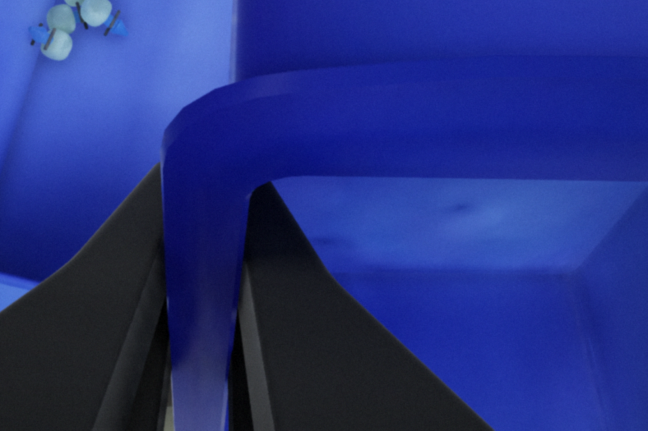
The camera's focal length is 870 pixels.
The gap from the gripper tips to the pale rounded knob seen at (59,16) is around twenty-seven centimetres.
